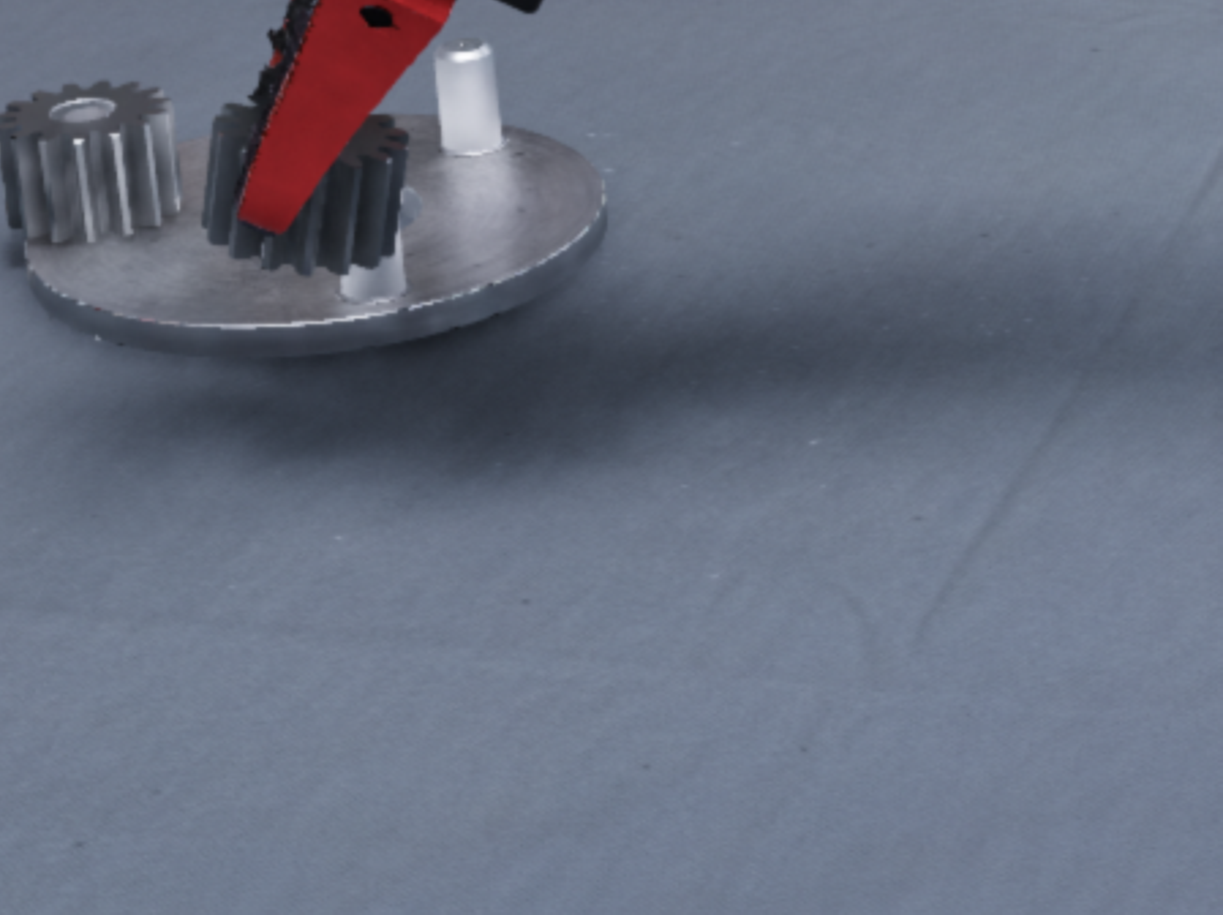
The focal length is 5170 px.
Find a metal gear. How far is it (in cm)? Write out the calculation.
Pixel: (61, 175)
Edge pixels: (0, 173), (176, 151)
Apparent span = sqrt((176 - 0)**2 + (173 - 151)**2) = 177 px
Physical span ~ 4.2 cm
Distance from the camera = focal length * physical span / apparent span = 5170 * 4.2 / 177 = 122.7 cm
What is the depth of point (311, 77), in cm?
106.6
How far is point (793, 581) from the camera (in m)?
1.025
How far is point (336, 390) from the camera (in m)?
1.139
